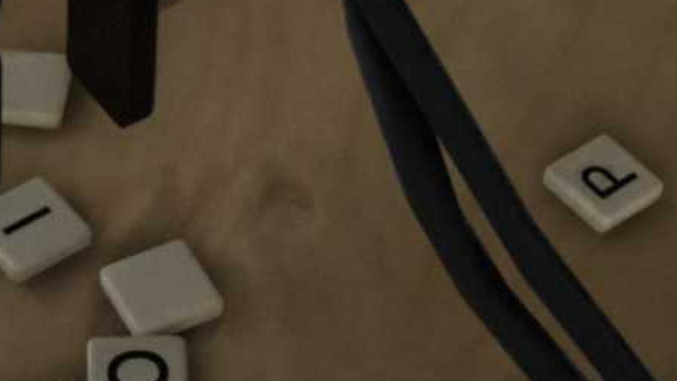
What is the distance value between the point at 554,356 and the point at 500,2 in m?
0.300

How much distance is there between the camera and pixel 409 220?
1.429 ft

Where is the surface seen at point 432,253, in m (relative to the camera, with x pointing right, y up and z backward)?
(0.019, -0.013, -0.430)

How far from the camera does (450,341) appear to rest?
16.35 inches

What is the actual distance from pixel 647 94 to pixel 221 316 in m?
0.116

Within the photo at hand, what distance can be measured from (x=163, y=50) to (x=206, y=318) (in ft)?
0.255

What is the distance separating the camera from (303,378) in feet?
1.332

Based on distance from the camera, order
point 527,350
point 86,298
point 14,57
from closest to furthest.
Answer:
point 527,350, point 86,298, point 14,57

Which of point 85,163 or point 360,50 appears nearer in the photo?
point 360,50

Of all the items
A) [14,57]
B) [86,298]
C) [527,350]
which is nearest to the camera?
[527,350]

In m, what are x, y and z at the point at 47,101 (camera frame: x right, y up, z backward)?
(-0.062, 0.019, -0.442)

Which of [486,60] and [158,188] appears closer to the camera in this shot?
[158,188]

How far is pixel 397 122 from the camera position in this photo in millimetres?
193

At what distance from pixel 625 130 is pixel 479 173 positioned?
27.6cm

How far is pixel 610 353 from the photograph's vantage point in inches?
7.30

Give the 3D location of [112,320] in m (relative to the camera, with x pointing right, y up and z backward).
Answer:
(-0.045, -0.026, -0.412)

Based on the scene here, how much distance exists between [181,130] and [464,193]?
62 millimetres

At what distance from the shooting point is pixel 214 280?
42.0 cm

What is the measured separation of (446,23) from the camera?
1.563 feet

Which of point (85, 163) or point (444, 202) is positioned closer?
point (444, 202)

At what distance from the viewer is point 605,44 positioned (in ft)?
1.563

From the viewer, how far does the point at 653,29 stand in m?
0.481

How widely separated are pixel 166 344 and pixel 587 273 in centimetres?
9.0
